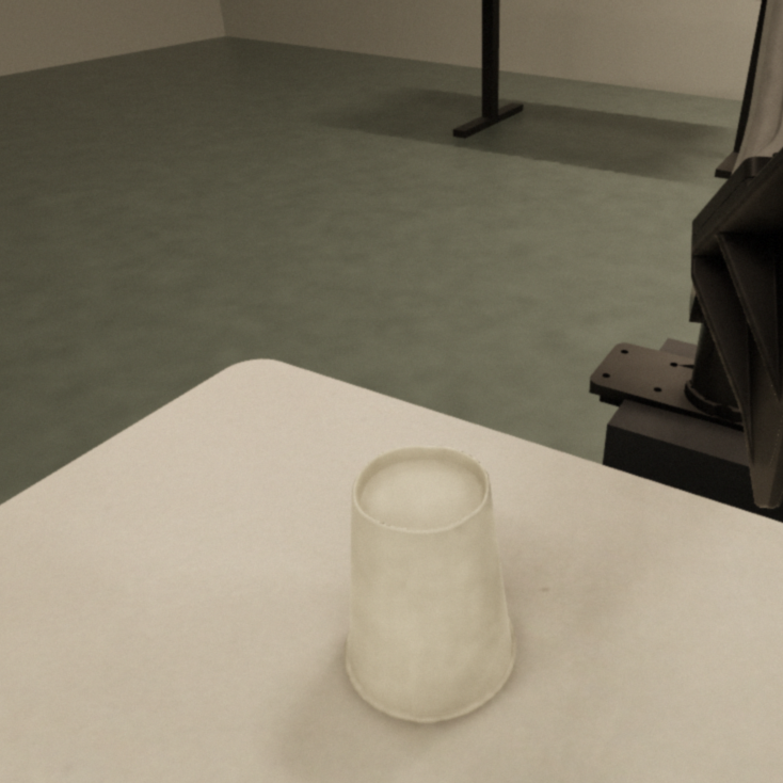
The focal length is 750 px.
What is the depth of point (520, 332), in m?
2.10
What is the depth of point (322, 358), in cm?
197.4
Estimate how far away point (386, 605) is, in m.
0.29
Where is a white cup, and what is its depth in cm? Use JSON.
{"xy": [462, 628], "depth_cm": 29.7}
